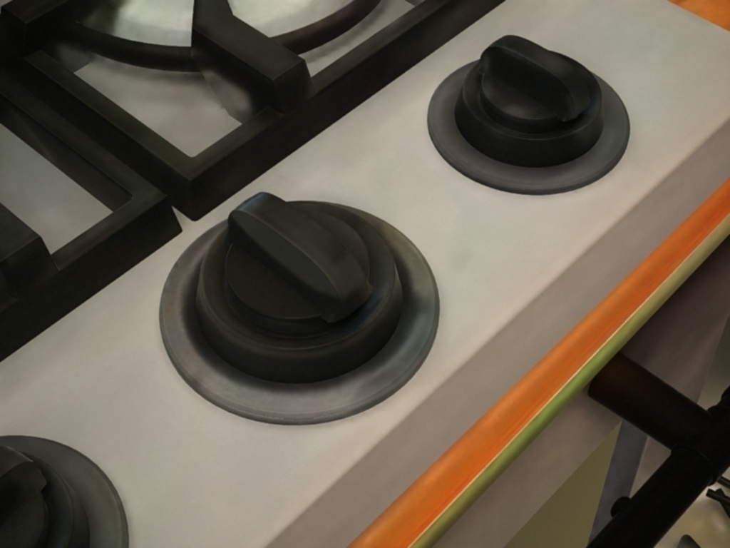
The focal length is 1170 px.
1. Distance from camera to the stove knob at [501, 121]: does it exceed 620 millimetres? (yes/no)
No.
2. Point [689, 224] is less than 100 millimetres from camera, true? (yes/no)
No.
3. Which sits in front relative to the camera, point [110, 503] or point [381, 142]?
point [110, 503]
